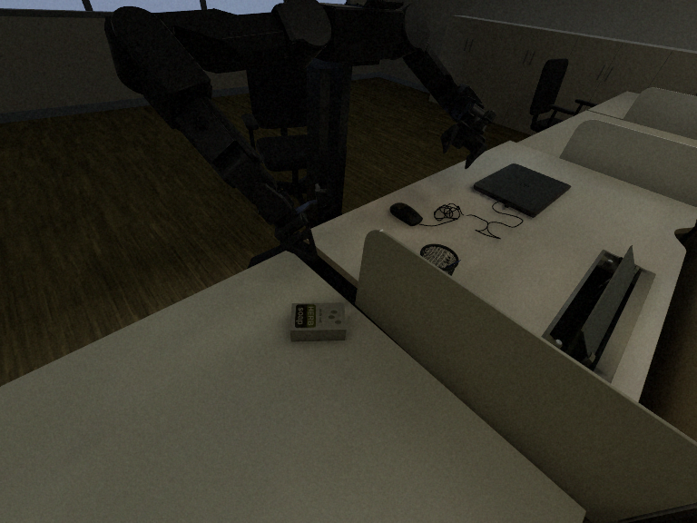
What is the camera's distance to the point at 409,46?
3.040ft

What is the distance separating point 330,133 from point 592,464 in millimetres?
1137

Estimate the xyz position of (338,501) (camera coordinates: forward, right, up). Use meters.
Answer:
(0.454, -0.014, -0.361)

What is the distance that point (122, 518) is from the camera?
1.376 feet

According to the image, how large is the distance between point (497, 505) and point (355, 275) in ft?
1.626

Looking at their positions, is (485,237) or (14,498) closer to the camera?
(14,498)

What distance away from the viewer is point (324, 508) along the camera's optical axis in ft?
1.466

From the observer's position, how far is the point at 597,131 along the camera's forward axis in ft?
4.406

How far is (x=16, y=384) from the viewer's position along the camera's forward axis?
536mm

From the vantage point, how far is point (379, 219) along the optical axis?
0.947 metres

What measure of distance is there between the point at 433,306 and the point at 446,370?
0.150m

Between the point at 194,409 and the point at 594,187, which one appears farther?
the point at 594,187

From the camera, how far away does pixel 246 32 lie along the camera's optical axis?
2.050 ft

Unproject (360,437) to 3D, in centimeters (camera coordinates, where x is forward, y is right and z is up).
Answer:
(52.1, 2.1, -30.3)

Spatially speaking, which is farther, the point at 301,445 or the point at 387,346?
the point at 387,346

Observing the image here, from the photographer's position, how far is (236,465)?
1.562 feet

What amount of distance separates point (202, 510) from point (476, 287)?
69.0cm
